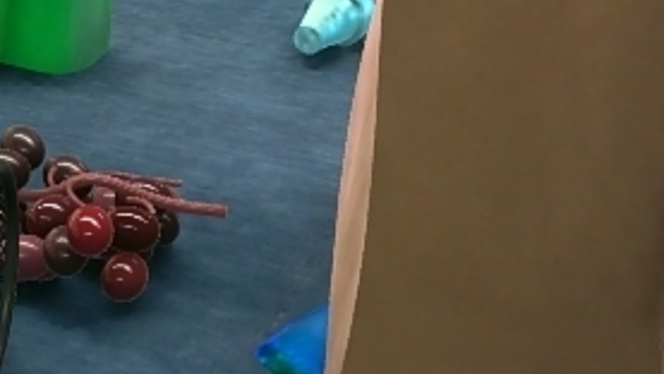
In the depth comparison of the dark red grapes near (70,221) and the green block near (49,15), the closer one is the dark red grapes.
From the viewpoint of this photo, the brown paper bag near (459,300) is 0.728 meters away.
Between the green block near (49,15) and the dark red grapes near (70,221), the distance is 0.202 meters.
In this image, the depth of the surface at (82,32) is roughly 1.014 meters.
The real-world distance between the surface at (82,32) and the brown paper bag near (459,300) is approximately 0.338 meters.
From the camera's viewpoint, the farther of the surface at (161,291) and the surface at (586,104) is the surface at (161,291).
